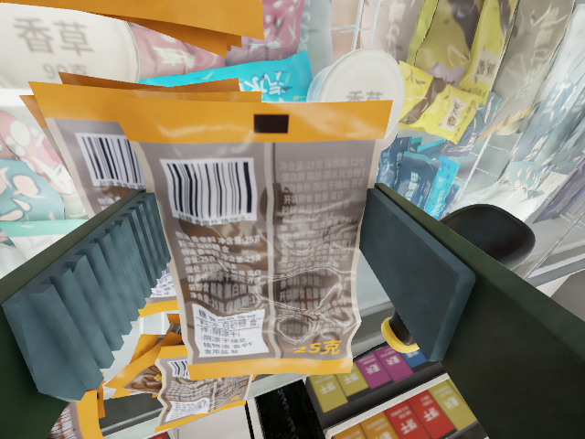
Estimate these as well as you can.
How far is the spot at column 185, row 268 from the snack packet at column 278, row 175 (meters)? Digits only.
0.047

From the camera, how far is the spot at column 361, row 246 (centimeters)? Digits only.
8.8

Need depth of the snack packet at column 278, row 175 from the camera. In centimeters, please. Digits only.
7.4

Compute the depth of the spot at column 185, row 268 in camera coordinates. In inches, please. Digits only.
3.5

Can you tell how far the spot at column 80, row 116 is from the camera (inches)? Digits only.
3.4

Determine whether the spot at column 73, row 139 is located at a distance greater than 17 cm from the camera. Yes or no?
No

